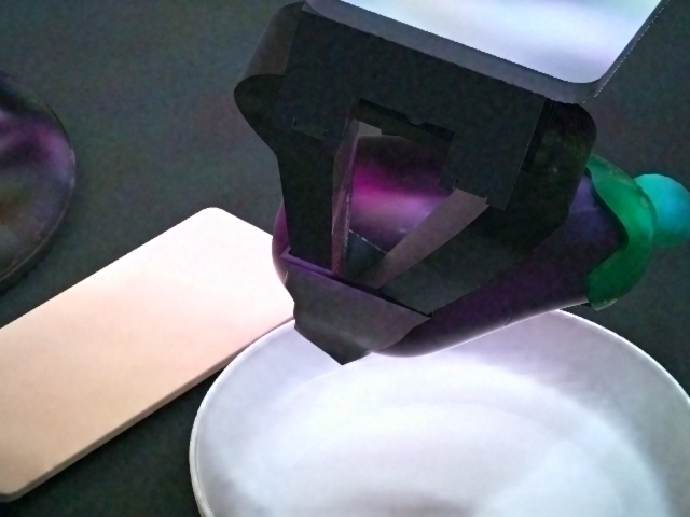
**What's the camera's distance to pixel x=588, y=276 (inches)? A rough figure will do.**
21 in

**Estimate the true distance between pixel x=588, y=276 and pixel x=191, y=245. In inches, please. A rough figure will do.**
5 in

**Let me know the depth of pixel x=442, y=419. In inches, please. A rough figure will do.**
24 in

